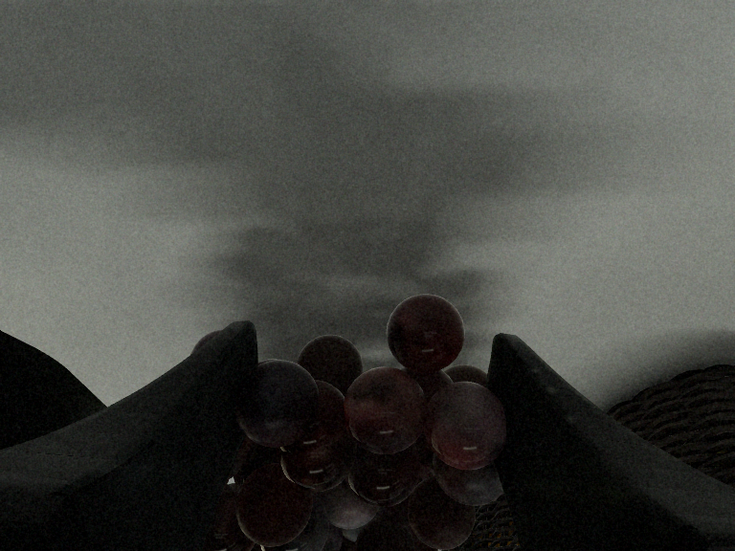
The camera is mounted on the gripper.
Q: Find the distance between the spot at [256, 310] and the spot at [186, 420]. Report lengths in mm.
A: 132 mm
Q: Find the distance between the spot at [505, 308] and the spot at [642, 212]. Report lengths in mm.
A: 62 mm
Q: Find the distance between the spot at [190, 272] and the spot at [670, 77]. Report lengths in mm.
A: 169 mm
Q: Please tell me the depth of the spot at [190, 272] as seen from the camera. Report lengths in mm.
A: 197 mm
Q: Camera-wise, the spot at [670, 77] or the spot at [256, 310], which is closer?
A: the spot at [670, 77]
